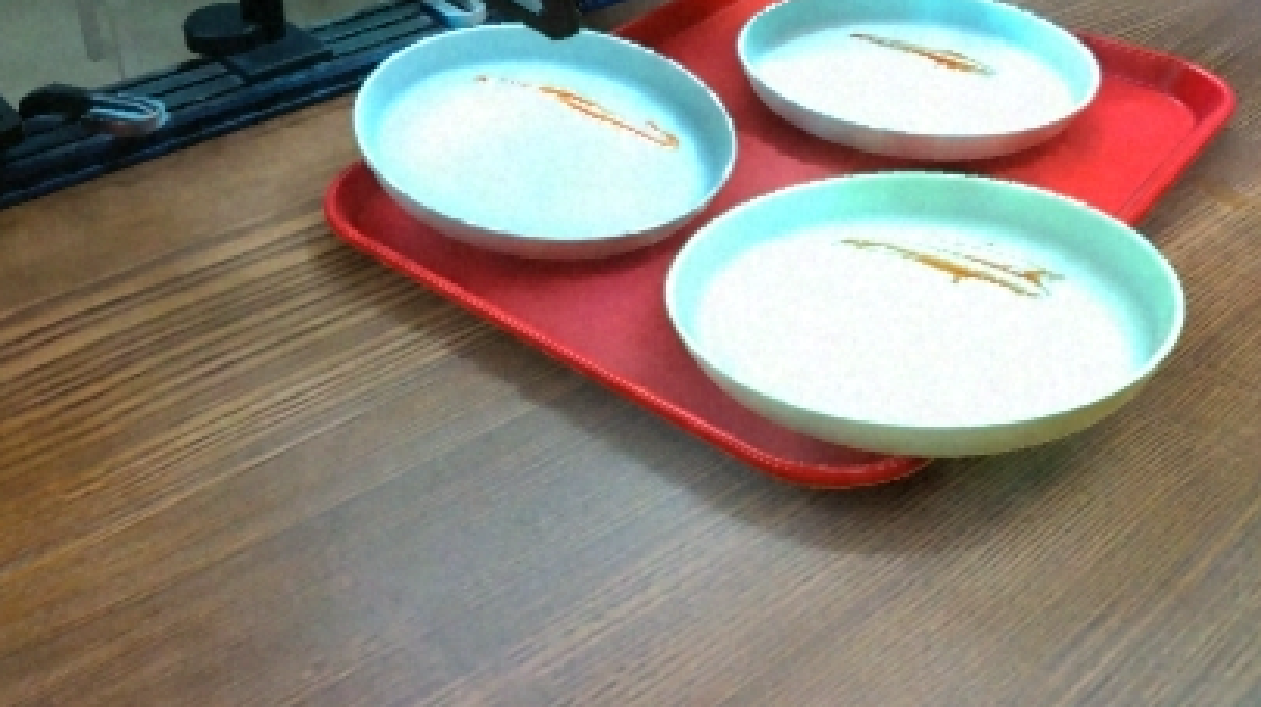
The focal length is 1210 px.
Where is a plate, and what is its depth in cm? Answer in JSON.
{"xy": [892, 57], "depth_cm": 69.1}
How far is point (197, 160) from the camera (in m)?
0.630
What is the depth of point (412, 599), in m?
0.385
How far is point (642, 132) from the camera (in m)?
0.614
